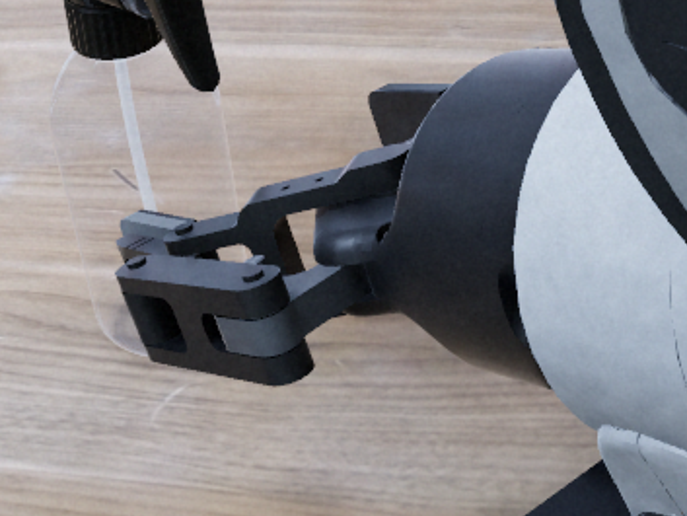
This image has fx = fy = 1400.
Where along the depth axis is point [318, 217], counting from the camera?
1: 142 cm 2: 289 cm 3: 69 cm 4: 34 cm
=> 4
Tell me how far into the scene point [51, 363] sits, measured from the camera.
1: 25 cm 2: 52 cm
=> 2
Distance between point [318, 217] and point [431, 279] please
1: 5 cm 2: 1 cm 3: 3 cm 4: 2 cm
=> 1
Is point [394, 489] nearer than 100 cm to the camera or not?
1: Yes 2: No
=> 1
